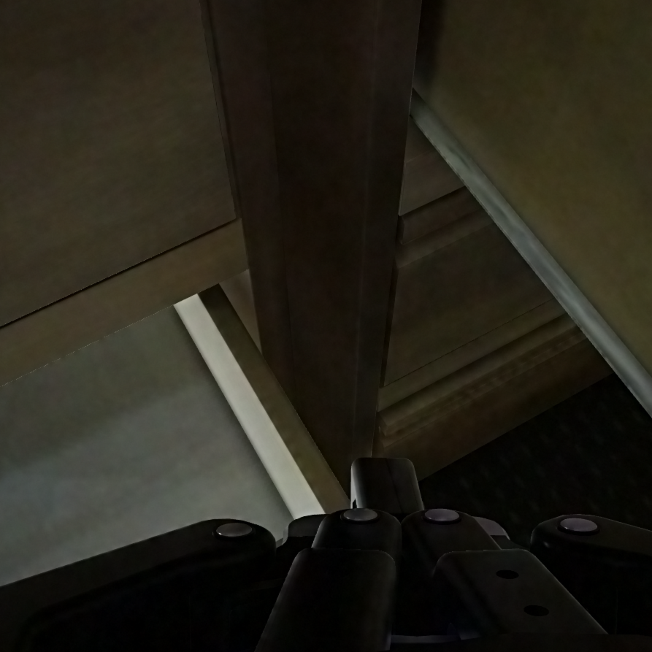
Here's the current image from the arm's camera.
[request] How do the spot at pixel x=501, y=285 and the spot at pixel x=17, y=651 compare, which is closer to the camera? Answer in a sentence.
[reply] That's the spot at pixel x=17, y=651.
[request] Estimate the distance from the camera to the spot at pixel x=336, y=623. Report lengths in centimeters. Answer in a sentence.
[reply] The camera is 8.0 cm from the spot at pixel x=336, y=623.
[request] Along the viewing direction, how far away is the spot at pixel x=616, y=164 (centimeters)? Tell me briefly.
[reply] 27.6 cm, roughly.
